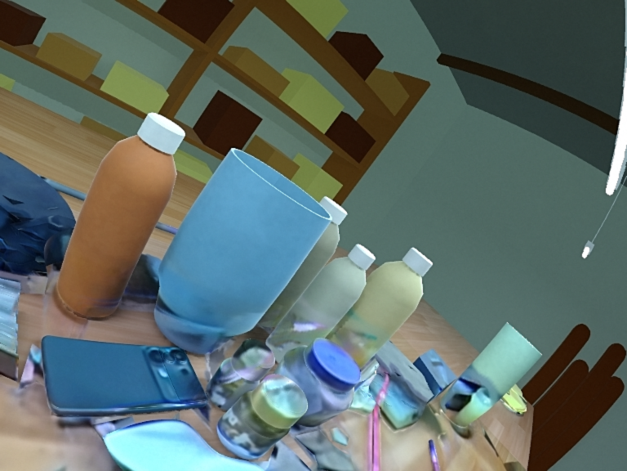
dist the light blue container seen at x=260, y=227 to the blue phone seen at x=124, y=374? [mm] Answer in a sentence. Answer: I'd say 186 millimeters.
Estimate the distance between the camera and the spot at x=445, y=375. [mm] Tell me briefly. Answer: Close to 665 millimeters.
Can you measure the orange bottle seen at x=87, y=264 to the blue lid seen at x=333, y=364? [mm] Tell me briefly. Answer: Straight line: 279 millimeters.
